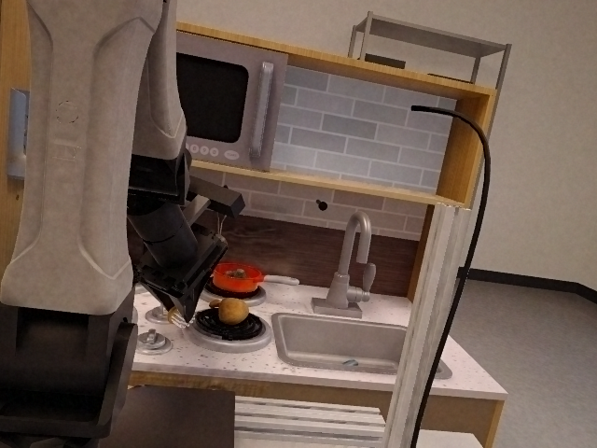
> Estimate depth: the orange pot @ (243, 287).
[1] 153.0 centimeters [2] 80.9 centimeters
[2]
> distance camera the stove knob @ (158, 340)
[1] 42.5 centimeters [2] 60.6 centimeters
[2]
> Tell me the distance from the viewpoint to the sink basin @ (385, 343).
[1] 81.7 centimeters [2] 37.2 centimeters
[1]
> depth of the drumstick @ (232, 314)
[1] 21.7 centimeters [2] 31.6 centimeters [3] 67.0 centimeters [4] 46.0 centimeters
[3]
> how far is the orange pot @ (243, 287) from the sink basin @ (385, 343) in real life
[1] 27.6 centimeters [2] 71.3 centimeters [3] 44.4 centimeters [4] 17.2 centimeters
[1]
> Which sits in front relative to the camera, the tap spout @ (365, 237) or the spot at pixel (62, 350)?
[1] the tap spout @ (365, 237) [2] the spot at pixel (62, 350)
[2]
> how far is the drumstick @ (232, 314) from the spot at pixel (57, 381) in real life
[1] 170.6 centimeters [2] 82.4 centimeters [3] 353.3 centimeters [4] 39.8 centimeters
[4]
